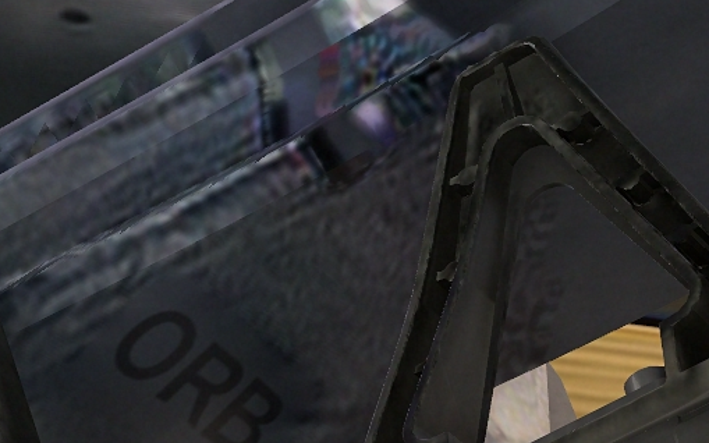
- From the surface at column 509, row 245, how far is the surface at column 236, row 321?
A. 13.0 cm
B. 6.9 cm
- B.
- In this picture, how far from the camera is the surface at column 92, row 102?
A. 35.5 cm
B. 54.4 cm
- B.
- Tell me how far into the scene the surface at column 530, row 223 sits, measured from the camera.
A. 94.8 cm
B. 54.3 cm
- B.
